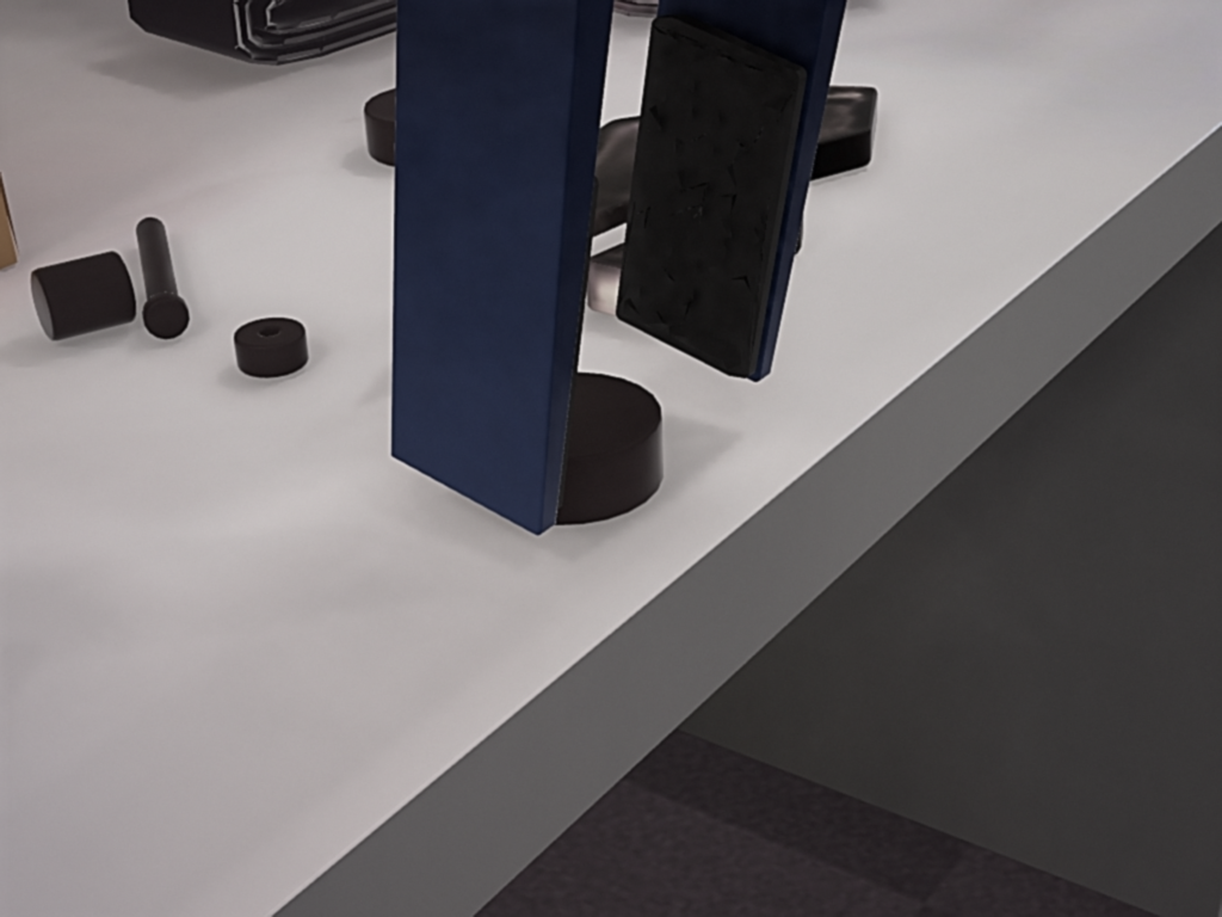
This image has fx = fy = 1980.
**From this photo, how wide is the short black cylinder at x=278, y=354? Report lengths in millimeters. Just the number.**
12

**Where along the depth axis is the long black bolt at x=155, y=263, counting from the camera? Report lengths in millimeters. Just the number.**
356

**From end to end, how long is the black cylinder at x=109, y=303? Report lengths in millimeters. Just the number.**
18

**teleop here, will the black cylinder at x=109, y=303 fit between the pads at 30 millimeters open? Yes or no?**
Yes

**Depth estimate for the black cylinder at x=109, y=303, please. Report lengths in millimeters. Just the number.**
340

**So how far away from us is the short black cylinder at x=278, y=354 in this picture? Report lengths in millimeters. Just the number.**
325

